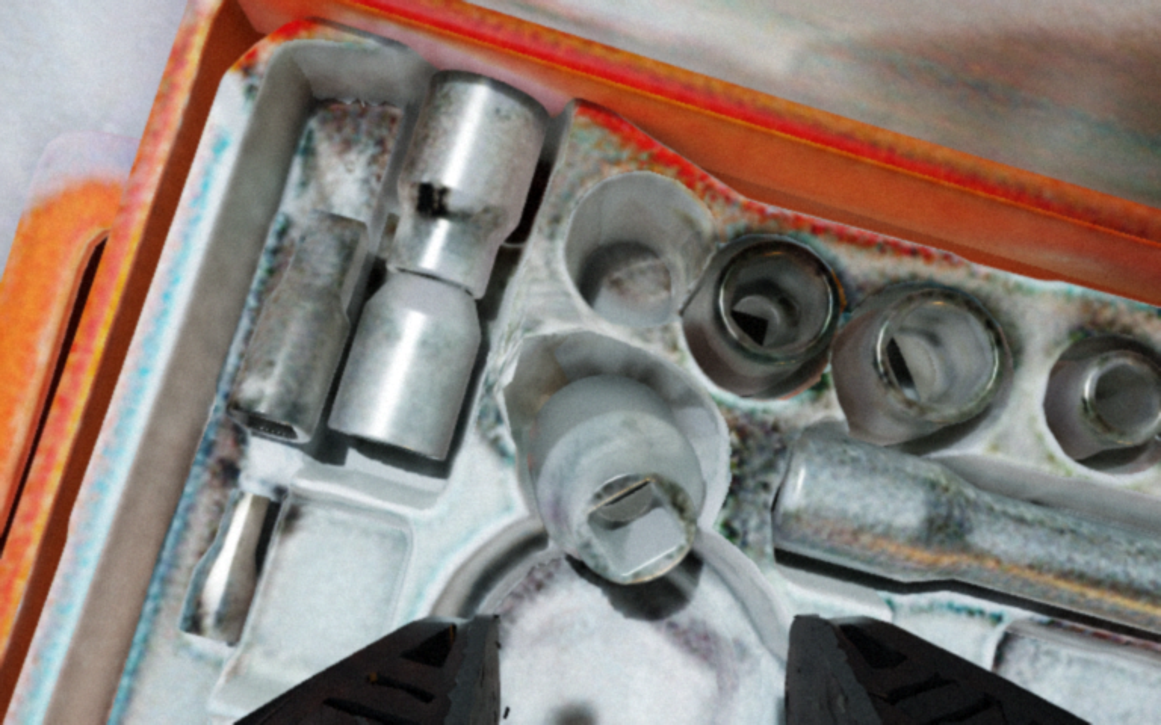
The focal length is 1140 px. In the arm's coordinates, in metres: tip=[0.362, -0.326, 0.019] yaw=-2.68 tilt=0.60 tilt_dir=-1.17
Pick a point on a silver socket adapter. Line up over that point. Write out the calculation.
Silver socket adapter: pixel (398, 396)
Spot straight below the gripper: (599, 596)
Gap right in the picture ≈ -0.021 m
Gap up in the picture ≈ 0.021 m
Picture right, in the arm's axes = (cos(yaw), sin(yaw)) = (cos(-2.68), sin(-2.68)) = (-0.895, -0.445)
Picture up, in the arm's axes = (-sin(yaw), cos(yaw)) = (0.445, -0.895)
Move = gap right × picture right + gap up × picture up = -0.021 × (-0.895, -0.445) + 0.021 × (0.445, -0.895) = (0.028, -0.009) m
Target = tip + move = (0.362, -0.326) + (0.028, -0.009) = (0.390, -0.335) m
Distance to move = √(0.028² + (-0.009)²) = 0.029 m
Lined up already (within 0.02 m)? 0.029 ≥ 0.02, so no
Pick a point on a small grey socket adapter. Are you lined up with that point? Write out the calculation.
Small grey socket adapter: pixel (324, 252)
Spot straight below the gripper: (599, 596)
Gap right in the picture ≈ -0.030 m
Gap up in the picture ≈ 0.037 m
Picture right, in the arm's axes = (cos(yaw), sin(yaw)) = (cos(-2.68), sin(-2.68)) = (-0.895, -0.445)
Picture up, in the arm's axes = (-sin(yaw), cos(yaw)) = (0.445, -0.895)
Move = gap right × picture right + gap up × picture up = -0.030 × (-0.895, -0.445) + 0.037 × (0.445, -0.895) = (0.043, -0.020) m
Target = tip + move = (0.362, -0.326) + (0.043, -0.020) = (0.405, -0.346) m
Distance to move = √(0.043² + (-0.020)²) = 0.047 m
Lined up (within 0.02 m)? 0.047 ≥ 0.02, so no
